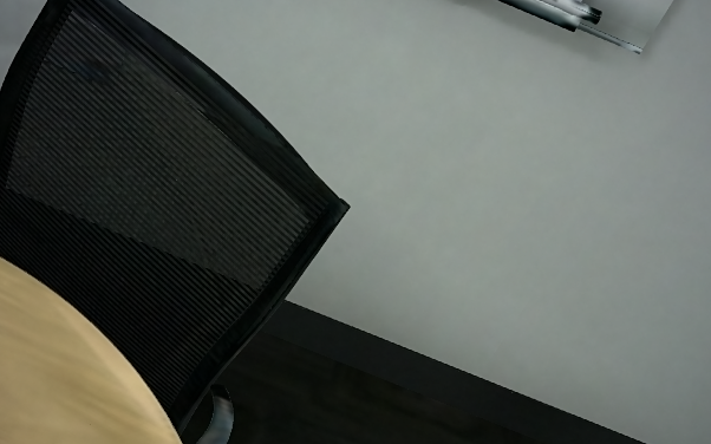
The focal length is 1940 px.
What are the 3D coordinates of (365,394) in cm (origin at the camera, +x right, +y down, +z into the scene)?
(1.7, 29.2, 327.6)

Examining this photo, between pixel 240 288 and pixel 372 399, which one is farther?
pixel 372 399

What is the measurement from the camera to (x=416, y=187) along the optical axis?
9.798 feet

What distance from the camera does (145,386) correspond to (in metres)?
2.218

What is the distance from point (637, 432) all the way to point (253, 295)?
3.911 ft

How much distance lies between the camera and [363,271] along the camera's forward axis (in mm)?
3141

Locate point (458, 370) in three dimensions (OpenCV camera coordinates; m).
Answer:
(0.174, 0.249, 3.257)

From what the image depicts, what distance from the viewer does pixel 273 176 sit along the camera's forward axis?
2.262 meters

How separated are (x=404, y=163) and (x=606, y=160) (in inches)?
12.19

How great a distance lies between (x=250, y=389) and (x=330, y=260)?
10.19 inches

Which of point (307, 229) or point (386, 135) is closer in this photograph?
point (307, 229)

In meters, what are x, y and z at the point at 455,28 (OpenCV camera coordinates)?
(0.142, -0.275, 2.756)

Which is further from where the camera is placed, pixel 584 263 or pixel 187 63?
pixel 584 263

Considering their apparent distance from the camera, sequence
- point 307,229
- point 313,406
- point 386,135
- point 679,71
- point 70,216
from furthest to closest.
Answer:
point 313,406, point 386,135, point 679,71, point 70,216, point 307,229

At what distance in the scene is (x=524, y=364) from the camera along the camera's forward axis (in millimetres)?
3217

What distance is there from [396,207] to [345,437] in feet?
1.401

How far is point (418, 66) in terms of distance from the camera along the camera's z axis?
2.818m

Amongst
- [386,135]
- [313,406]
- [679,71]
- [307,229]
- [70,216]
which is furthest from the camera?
[313,406]

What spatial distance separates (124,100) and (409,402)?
112.4 cm

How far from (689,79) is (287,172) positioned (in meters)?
0.745

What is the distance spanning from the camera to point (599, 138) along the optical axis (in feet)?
9.327

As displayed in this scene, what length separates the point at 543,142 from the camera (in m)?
2.870

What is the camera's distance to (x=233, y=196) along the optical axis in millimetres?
2294
